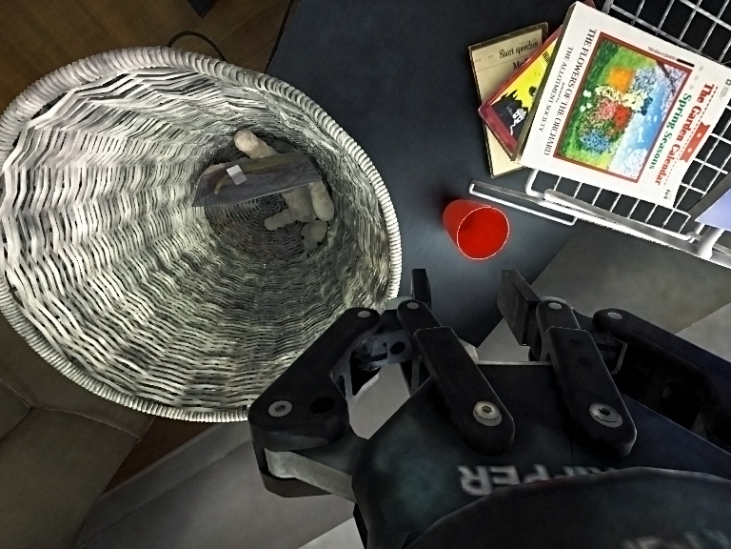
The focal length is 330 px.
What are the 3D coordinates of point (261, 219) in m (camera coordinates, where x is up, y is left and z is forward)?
(0.081, 0.151, 0.508)

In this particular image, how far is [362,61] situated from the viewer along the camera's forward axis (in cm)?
44.1

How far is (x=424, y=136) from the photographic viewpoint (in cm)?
48.5

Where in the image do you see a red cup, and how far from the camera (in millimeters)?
(473,218), 535 millimeters

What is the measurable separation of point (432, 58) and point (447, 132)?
9.6cm

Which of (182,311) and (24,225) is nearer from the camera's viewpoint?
(24,225)

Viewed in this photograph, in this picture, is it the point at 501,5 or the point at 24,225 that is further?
the point at 501,5

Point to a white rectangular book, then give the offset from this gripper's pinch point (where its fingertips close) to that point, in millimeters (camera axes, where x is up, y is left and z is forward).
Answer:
[620,83], offset (183, -187, 122)

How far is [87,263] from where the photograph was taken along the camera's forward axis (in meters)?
0.314

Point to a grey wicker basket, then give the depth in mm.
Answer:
(174, 97), 245 mm

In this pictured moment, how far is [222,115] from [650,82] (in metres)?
0.400

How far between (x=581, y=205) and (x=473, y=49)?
28.6 cm

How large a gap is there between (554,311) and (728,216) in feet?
0.399

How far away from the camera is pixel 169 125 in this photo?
0.316 m

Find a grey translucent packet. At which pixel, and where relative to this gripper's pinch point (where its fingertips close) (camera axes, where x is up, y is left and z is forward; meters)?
(239, 180), offset (0.120, 0.202, 0.252)

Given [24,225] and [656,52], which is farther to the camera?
[656,52]

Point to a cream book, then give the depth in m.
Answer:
(499,60), 0.436 m

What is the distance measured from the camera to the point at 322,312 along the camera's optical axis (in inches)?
15.43

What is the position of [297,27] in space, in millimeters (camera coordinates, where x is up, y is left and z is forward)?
(307, 82, 422)

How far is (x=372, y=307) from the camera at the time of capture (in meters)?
0.304

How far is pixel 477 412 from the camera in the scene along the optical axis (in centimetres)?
7.1

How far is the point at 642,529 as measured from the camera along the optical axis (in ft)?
0.104
